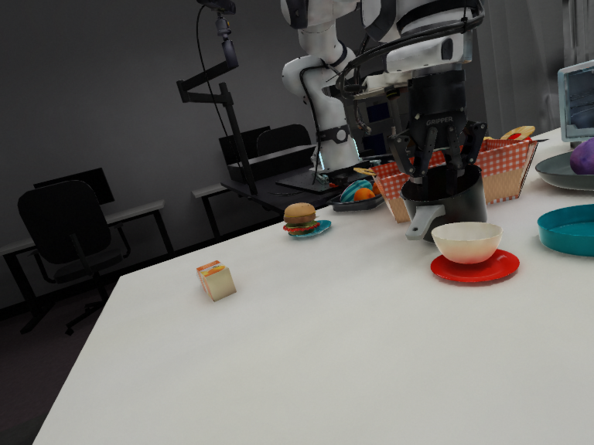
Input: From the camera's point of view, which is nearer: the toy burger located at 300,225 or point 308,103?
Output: toy burger located at 300,225
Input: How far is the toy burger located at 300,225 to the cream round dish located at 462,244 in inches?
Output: 15.0
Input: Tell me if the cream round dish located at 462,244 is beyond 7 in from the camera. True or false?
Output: True
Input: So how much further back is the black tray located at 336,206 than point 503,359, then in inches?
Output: 23.3
